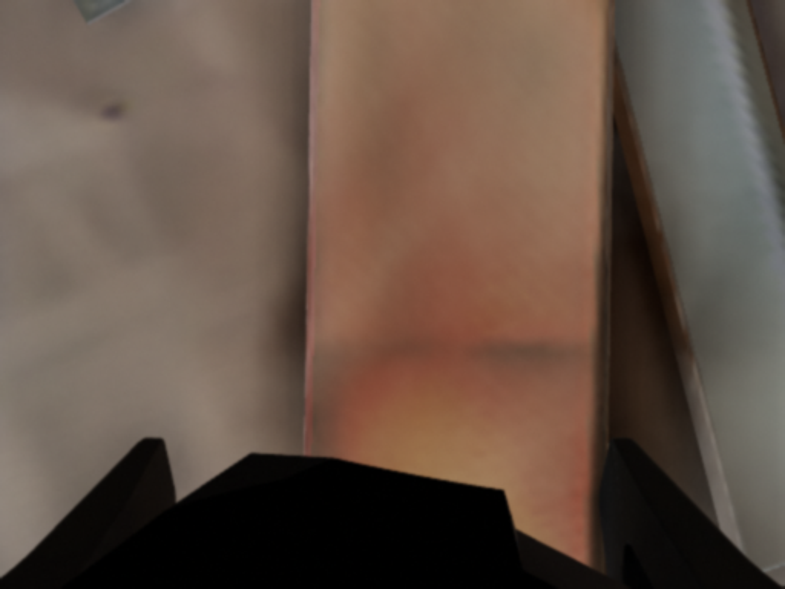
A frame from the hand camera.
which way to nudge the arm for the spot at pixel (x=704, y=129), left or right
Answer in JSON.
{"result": "right"}

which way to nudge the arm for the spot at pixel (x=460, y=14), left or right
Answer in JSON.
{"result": "right"}

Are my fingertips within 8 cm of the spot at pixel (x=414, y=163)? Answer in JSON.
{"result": true}

